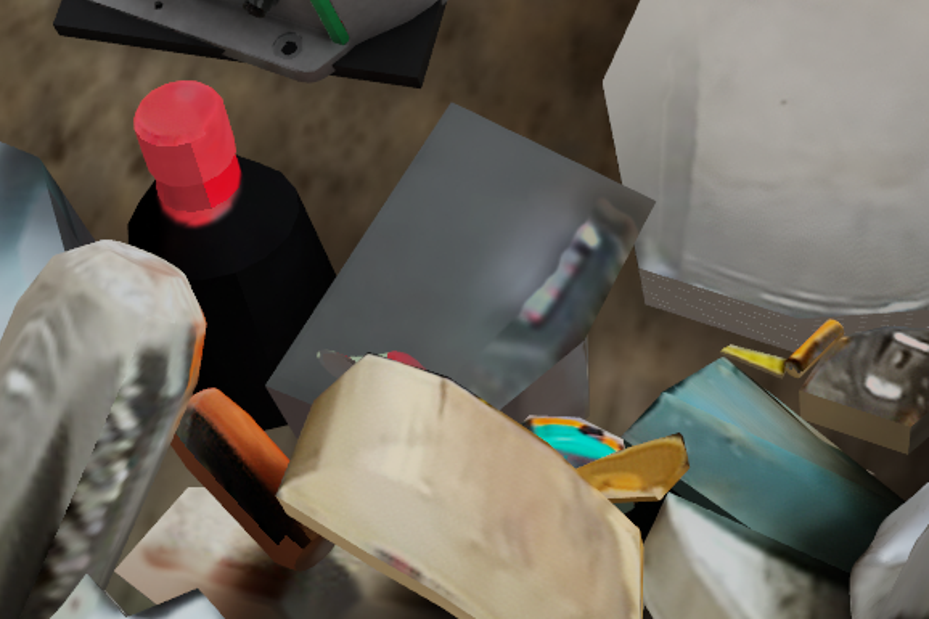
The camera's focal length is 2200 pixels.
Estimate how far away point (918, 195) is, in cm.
100.9
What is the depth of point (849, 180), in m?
1.019
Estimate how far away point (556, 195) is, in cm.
97.8
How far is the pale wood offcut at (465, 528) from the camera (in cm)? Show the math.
Real span ≈ 7.4 cm
Opposite edges: (424, 596), (527, 429)
Span in pixels = √((527 - 424)² + (596 - 429)²) = 196 px
Depth = focal length × real span / span in pixels = 2200 × 7.4 / 196 = 83.1 cm
